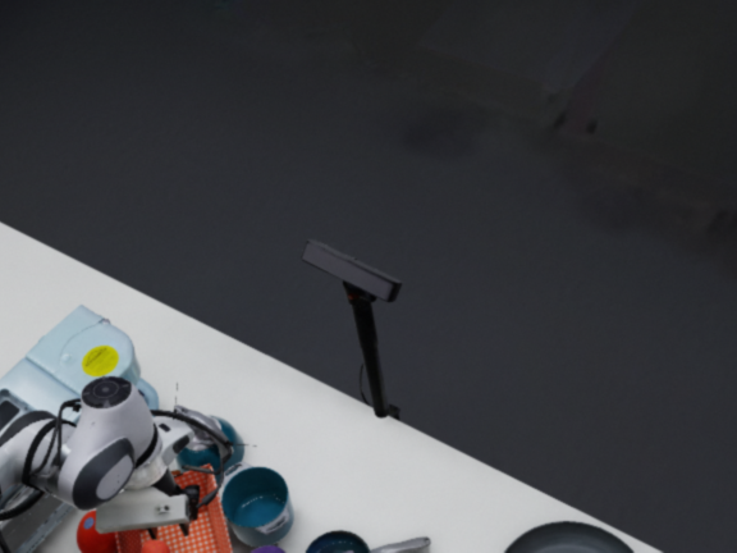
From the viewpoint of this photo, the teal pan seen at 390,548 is 188 cm away.
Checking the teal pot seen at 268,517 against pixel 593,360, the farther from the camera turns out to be pixel 593,360.
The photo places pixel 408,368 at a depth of 308 cm.
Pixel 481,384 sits 302 cm from the camera.
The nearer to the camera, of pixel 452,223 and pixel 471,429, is pixel 471,429.
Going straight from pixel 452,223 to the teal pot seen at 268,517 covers 158 cm.
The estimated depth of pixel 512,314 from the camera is 315 cm.
